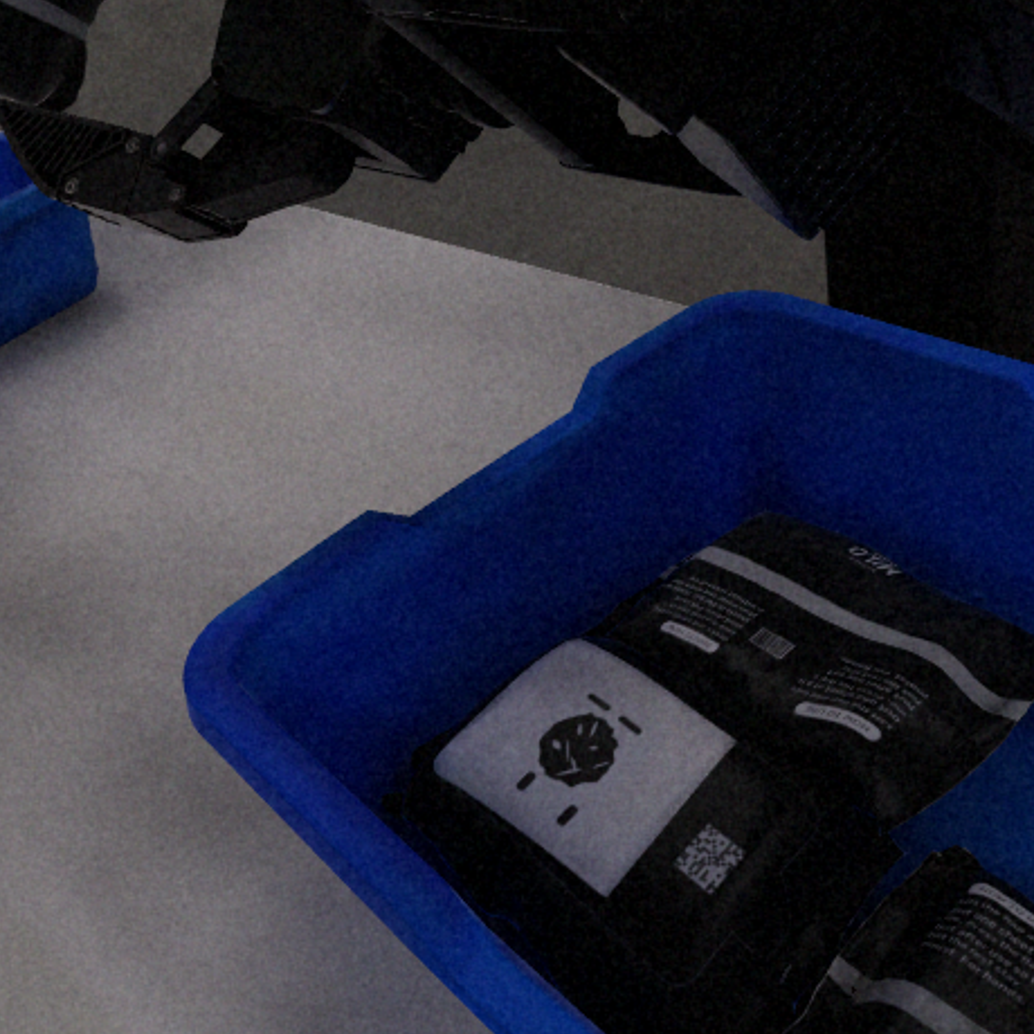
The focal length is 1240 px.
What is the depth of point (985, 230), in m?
0.926
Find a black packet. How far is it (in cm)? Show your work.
Location: (630, 767)
Opposite edges: (469, 710), (808, 984)
Span in the image = sqrt((808 - 469)^2 + (984 - 710)^2) = 436 px
True span: about 11.1 cm
Distance = focal length * true span / span in the image = 1240 * 11.1 / 436 = 31.6 cm
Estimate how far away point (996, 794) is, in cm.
33.4
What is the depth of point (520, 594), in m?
0.382
